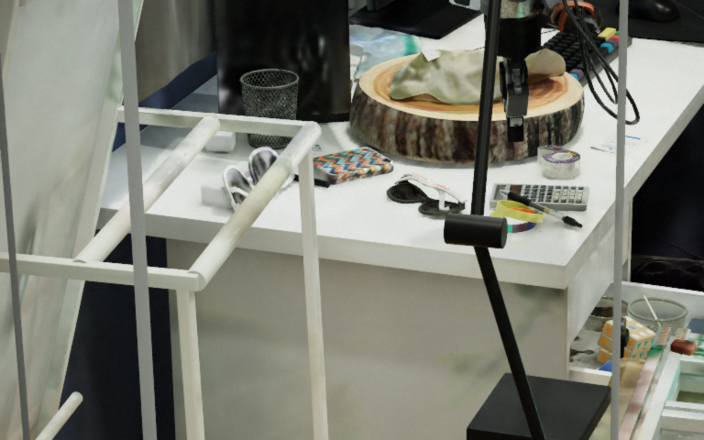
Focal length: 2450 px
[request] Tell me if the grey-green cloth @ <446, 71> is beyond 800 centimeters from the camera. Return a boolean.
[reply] False
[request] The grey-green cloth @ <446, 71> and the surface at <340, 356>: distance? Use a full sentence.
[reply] The distance of the grey-green cloth @ <446, 71> from the surface at <340, 356> is about 47 centimeters.
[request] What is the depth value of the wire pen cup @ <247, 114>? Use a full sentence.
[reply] In this image, the depth of the wire pen cup @ <247, 114> is roughly 359 centimeters.
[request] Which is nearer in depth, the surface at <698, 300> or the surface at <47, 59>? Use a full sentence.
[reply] Depth-wise, of the surface at <698, 300> and the surface at <47, 59>, the nearer is the surface at <47, 59>.
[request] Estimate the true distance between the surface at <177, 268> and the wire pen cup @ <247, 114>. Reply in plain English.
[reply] Straight-line distance, the surface at <177, 268> to the wire pen cup @ <247, 114>: 28 centimeters.
